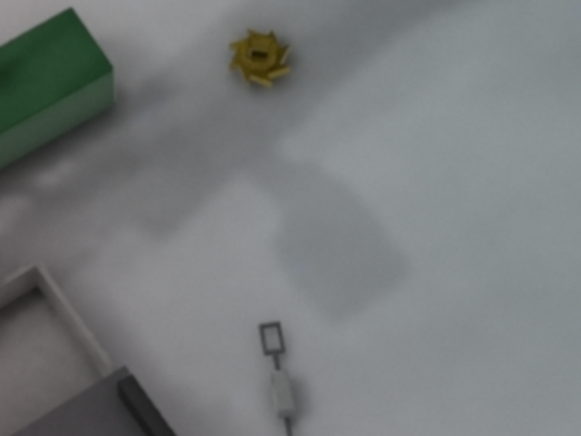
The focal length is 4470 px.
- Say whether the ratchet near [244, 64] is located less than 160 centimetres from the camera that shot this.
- nope
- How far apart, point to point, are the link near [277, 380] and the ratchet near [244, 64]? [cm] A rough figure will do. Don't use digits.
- seventeen centimetres
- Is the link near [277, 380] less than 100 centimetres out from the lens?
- nope
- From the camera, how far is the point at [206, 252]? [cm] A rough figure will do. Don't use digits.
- two hundred twelve centimetres
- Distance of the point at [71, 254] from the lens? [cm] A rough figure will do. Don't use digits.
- two hundred twelve centimetres
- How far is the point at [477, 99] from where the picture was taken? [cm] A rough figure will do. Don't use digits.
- two hundred fifteen centimetres
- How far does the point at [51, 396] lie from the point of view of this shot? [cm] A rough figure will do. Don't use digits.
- two hundred eight centimetres
